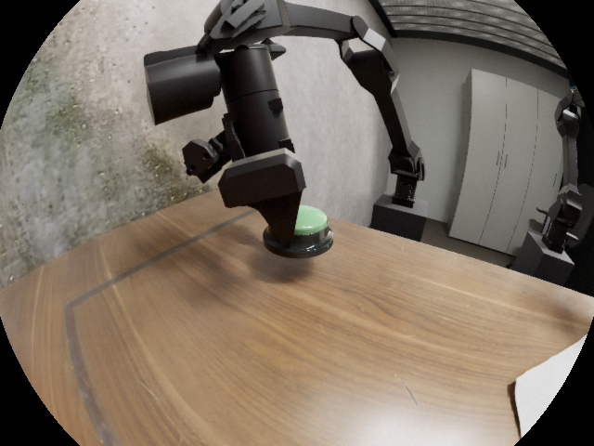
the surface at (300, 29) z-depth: 18.1 centimeters
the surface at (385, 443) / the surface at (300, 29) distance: 40.4 centimeters
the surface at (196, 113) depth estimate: 49.7 centimeters
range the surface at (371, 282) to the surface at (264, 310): 13.9 centimeters
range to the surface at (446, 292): 22.6 centimeters
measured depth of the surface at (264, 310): 21.8 centimeters
